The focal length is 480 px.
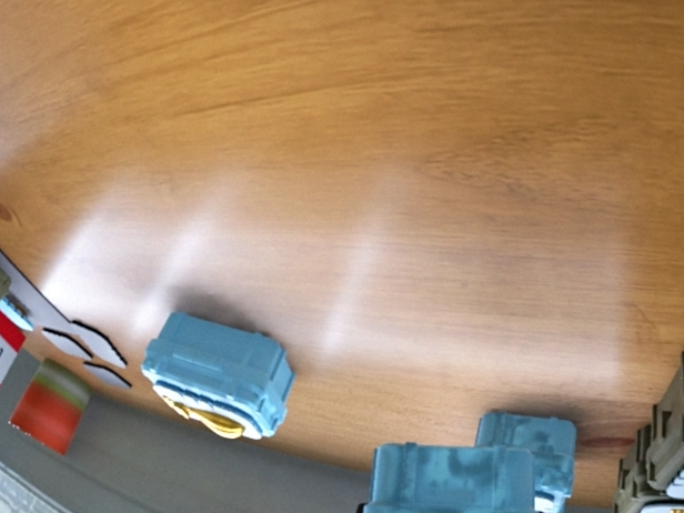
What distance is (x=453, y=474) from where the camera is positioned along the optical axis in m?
0.166

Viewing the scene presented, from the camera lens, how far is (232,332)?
0.317m

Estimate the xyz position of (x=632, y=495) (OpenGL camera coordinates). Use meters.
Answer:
(0.172, -0.144, -0.228)

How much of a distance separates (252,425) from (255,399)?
0.087 feet

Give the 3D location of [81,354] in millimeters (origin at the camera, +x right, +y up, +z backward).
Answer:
(-328, -113, -536)

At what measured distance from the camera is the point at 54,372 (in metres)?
0.659

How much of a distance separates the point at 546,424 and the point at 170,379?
24.8 centimetres

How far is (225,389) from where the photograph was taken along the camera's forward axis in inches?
11.41

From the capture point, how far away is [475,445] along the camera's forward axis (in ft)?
0.927

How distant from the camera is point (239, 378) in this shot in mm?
290

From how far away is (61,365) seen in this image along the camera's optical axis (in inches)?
26.30

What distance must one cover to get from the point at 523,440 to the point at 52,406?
0.679 m

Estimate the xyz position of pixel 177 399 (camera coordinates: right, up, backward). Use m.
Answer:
(-0.118, -0.096, -0.316)

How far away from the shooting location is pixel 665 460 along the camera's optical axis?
0.186 meters

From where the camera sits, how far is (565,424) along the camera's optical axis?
0.271 meters

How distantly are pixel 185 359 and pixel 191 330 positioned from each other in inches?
0.99

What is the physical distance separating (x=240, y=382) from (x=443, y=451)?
0.156 meters
